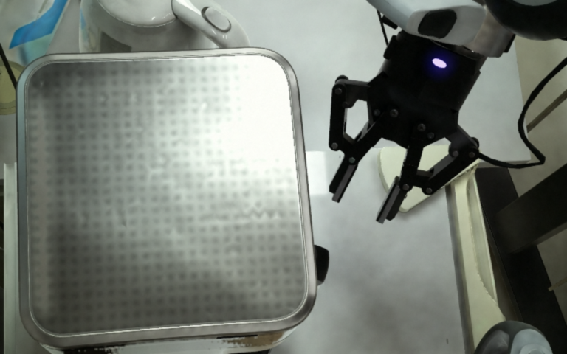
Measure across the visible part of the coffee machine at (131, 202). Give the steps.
Physical size ≈ 19.7 cm
Opposite edges: (17, 204), (309, 199)
Apparent size = √((309 − 17)² + (204 − 199)²) = 292 px
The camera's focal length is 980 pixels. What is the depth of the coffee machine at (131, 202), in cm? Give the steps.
Depth = focal length × physical size / apparent size = 980 × 19.7 / 292 = 66.1 cm
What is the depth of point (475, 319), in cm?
104.0
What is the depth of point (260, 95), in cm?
69.2
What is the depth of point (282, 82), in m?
0.697
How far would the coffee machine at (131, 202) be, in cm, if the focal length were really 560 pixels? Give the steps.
Depth = focal length × physical size / apparent size = 560 × 19.7 / 292 = 37.8 cm
